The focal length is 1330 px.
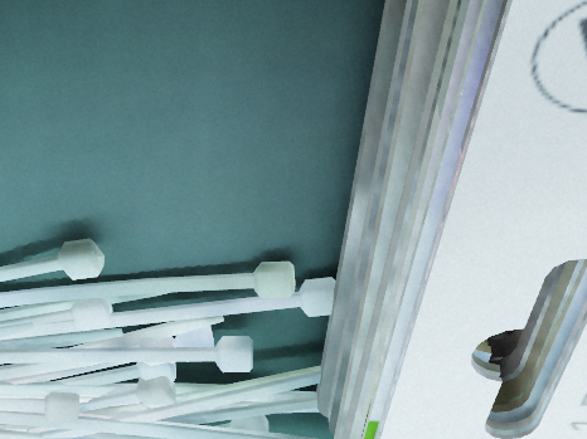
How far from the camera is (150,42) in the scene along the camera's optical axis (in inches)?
5.41

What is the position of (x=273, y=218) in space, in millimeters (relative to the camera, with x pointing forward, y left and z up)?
(159, 2, 0)

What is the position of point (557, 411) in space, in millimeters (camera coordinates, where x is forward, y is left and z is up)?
(146, -29, -21)

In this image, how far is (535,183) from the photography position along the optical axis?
11.8 cm

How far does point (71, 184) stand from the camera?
15.3cm

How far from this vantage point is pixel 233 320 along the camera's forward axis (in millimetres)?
173

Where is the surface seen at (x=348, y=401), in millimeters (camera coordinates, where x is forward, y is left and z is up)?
(165, -7, -23)

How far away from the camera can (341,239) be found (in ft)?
0.53

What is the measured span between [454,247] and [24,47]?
1.93 inches

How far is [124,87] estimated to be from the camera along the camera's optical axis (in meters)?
0.14

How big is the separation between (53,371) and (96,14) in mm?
58

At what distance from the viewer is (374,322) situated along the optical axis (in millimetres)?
146

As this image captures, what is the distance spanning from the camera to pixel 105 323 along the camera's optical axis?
168 mm

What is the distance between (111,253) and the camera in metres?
0.16
